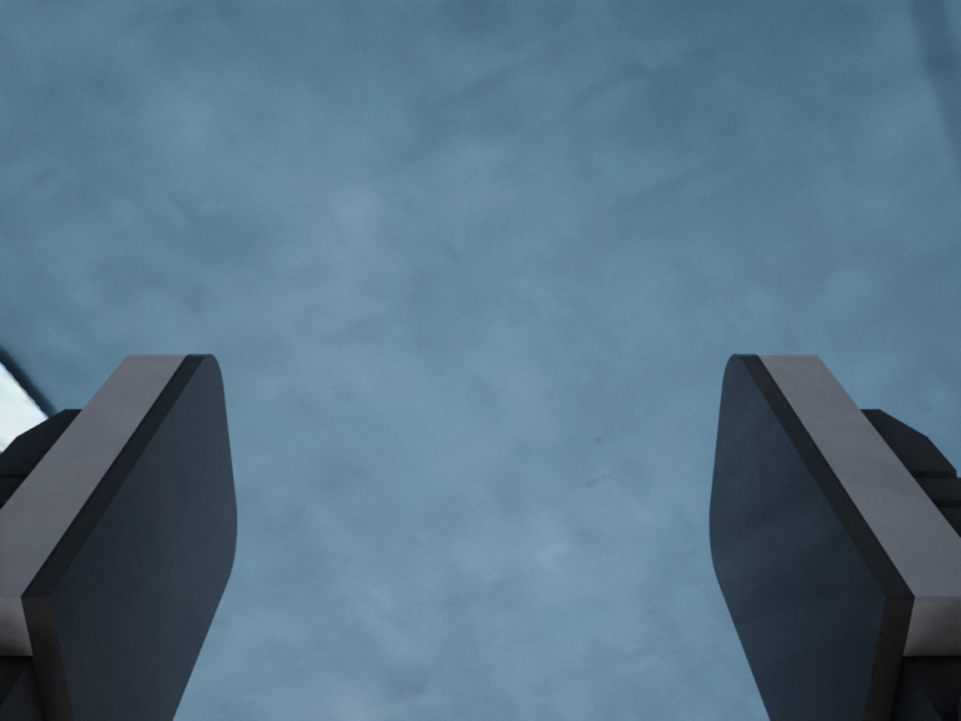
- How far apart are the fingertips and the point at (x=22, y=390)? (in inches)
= 7.2
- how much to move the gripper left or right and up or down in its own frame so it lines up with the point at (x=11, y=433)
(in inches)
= 4.3 left, 2.7 down
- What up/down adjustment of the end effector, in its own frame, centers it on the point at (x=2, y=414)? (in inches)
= 2.5 down
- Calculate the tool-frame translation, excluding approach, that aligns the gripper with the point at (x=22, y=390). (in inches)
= 4.1 left, 2.3 down
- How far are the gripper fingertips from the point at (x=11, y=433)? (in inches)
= 7.5
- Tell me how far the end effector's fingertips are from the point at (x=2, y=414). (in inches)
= 7.4
